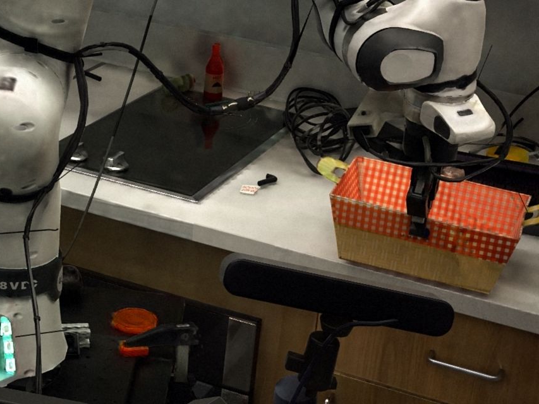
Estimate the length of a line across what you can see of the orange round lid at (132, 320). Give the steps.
True span ≈ 6.5 cm
Endpoints: (111, 320), (157, 320)
Span in the image = 157 - 111 = 46 px
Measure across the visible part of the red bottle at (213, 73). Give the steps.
True span ≈ 10.6 cm
Endpoints: (212, 100), (216, 44)
Span in the image = √((216 - 212)² + (100 - 44)²) = 56 px
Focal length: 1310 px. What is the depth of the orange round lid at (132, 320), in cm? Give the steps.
Depth = focal length × true span / span in the image = 1310 × 6.5 / 46 = 185.1 cm
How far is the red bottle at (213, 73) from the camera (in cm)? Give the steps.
Depth = focal length × true span / span in the image = 1310 × 10.6 / 56 = 248.0 cm
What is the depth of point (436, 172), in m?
1.725
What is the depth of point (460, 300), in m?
1.816
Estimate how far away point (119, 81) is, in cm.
255.7
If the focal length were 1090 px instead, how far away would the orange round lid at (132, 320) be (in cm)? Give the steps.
Depth = focal length × true span / span in the image = 1090 × 6.5 / 46 = 154.0 cm
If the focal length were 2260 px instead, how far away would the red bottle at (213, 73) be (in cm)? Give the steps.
Depth = focal length × true span / span in the image = 2260 × 10.6 / 56 = 427.8 cm
